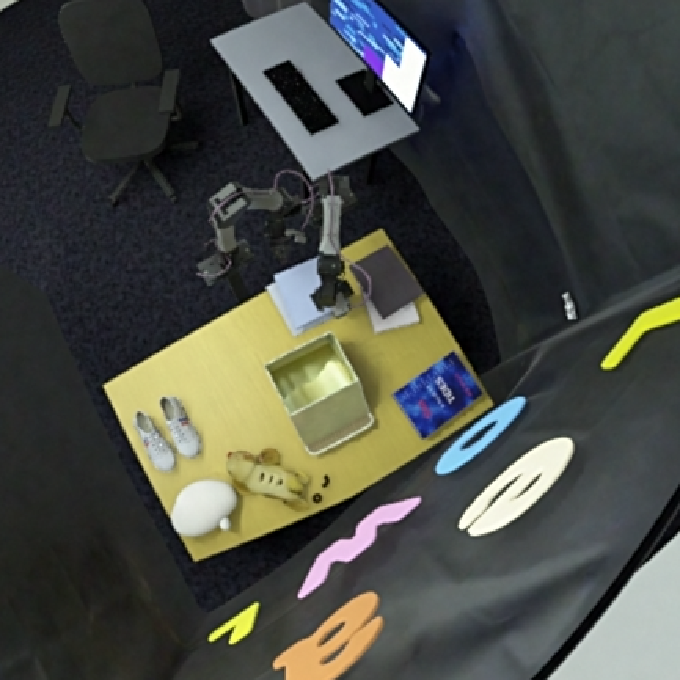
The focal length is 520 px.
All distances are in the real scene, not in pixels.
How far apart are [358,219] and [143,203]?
4.041 feet

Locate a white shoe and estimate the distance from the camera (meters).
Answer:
(173, 409), 1.778 meters

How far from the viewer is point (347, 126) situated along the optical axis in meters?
2.07

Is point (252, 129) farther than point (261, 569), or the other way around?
point (252, 129)

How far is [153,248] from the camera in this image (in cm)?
268.9

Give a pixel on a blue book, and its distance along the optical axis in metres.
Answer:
[445, 387], 1.820 metres

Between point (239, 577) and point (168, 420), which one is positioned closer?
point (168, 420)

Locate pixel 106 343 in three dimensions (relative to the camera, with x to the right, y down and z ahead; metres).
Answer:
(-1.250, 0.011, 2.564)

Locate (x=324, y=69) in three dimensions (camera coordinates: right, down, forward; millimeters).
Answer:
(-50, -1234, 2138)

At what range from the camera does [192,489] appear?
1.67 m

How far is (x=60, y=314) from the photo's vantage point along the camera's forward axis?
8.474ft

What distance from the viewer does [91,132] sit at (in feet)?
7.58

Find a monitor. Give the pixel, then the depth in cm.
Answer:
[355,0], 168.4 cm

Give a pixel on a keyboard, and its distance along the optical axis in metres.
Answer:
(294, 93), 2.072 metres

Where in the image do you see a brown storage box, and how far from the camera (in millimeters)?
(325, 402), 1674 millimeters

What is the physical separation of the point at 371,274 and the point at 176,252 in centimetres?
130.7

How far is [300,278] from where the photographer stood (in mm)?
1876

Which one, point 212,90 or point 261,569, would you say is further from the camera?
point 212,90

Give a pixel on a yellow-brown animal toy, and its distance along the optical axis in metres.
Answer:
[267, 475], 1.691 metres

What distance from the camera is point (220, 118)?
9.475 feet

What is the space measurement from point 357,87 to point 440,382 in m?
1.33

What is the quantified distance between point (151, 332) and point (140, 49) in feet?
4.81

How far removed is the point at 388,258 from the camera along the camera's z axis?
1.91 meters
